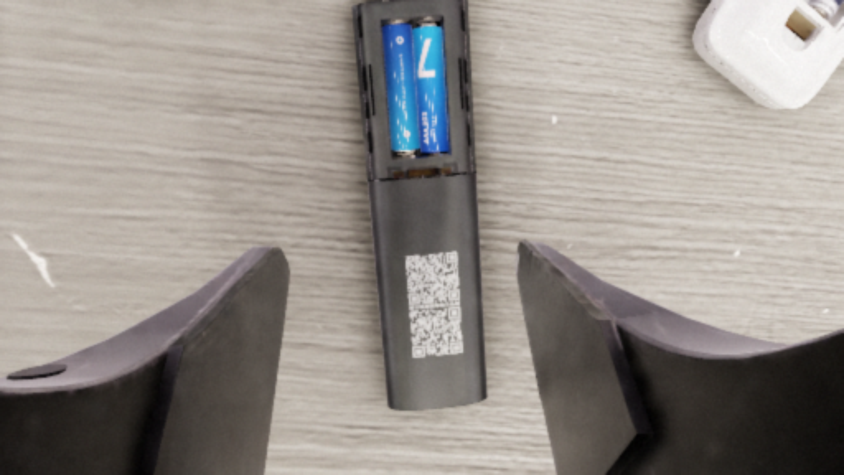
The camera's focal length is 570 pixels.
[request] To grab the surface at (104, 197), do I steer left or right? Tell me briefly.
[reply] Left, no doubt.
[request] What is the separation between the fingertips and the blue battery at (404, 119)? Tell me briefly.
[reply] The blue battery at (404, 119) is 6.6 centimeters away.
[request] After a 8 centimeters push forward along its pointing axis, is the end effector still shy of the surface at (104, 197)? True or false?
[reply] false
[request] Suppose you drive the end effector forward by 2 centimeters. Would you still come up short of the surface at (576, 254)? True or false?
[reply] true
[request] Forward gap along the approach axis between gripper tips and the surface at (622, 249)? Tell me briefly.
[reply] It's 3.9 centimeters.
